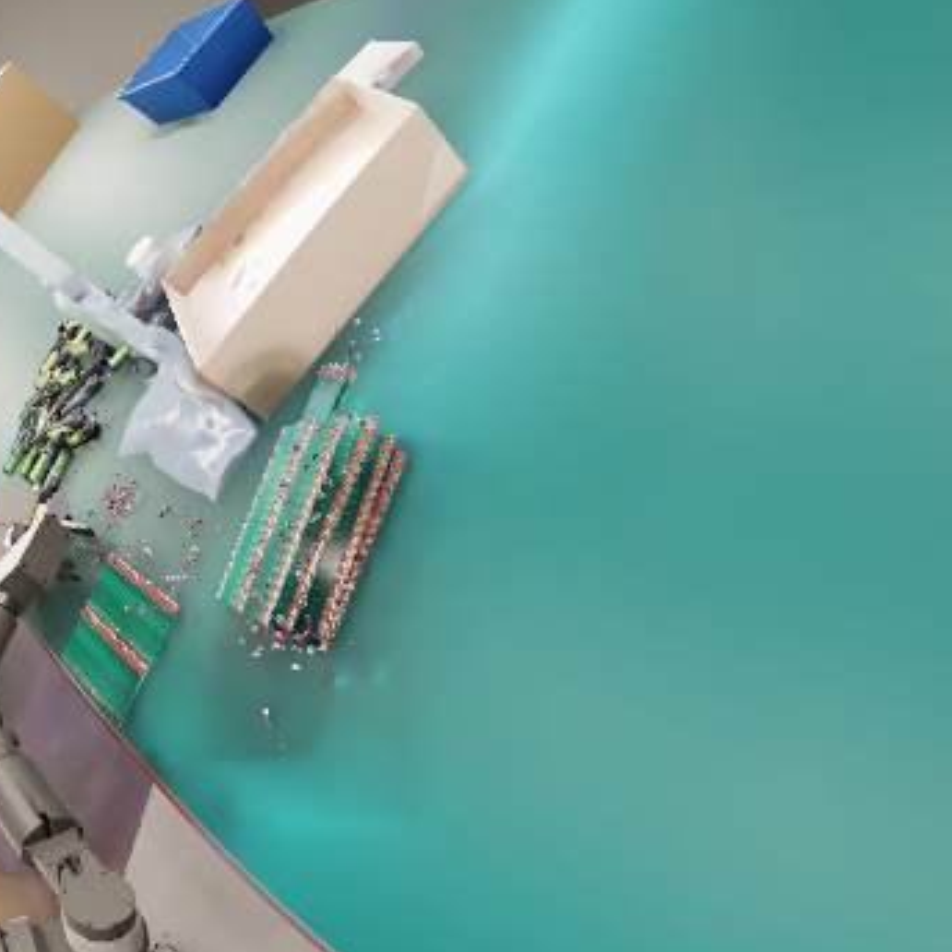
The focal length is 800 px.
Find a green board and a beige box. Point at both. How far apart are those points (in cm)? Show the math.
Green board: pixel (117, 651), depth ≈ 87.5 cm
Beige box: pixel (344, 258), depth ≈ 92.9 cm
Difference across the image ≈ 54.9 cm
Depth difference = 92.9 − 87.5 = 5.4 cm
Total distance = √(difference across the image² + depth difference²) = √(54.9² + 5.4²) = 55.2 cm
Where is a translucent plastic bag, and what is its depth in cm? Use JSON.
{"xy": [197, 410], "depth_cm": 99.4}
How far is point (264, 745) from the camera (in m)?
0.679
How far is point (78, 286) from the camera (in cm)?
106.4
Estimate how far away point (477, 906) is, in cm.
48.8
